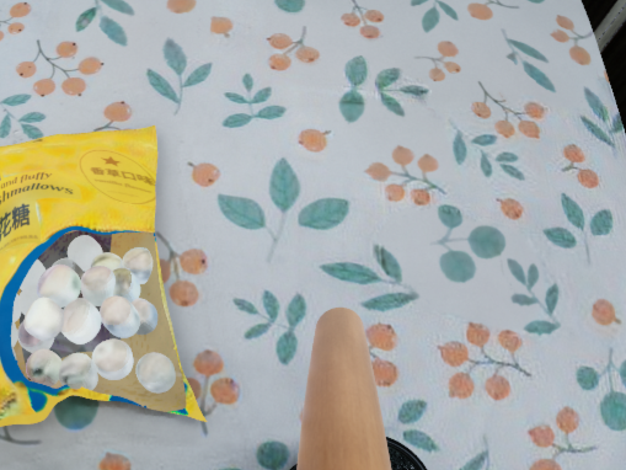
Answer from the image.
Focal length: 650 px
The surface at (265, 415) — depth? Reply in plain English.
Maybe 0.466 m.
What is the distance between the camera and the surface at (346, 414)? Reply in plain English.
Roughly 0.191 m.
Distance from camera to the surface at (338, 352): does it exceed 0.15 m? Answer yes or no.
yes
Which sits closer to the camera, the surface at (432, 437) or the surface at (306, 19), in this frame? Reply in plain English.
That's the surface at (432, 437).
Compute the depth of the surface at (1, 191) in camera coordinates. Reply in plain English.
Depth: 0.445 m.
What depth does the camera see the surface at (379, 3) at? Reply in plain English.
About 0.652 m.
